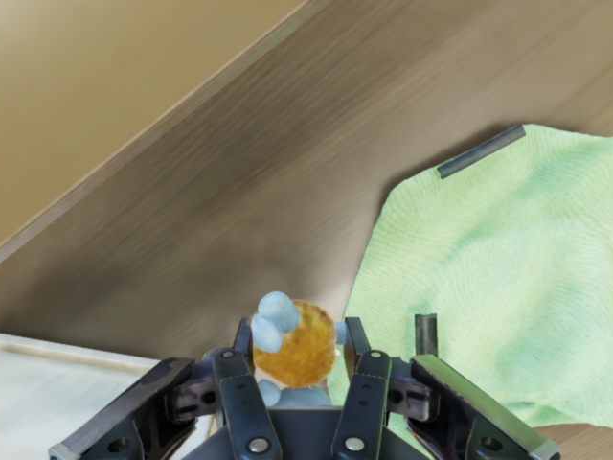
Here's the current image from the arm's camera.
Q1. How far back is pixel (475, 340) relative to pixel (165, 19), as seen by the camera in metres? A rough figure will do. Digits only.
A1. 0.15

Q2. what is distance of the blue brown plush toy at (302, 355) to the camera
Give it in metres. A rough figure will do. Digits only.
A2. 0.18

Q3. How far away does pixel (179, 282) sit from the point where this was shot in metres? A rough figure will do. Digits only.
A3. 0.25

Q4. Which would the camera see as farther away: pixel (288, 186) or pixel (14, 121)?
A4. pixel (288, 186)

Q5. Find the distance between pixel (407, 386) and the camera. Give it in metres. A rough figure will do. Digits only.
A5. 0.16

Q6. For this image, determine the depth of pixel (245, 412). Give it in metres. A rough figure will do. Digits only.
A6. 0.12

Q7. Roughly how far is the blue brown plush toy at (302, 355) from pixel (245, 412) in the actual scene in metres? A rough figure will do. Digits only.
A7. 0.06

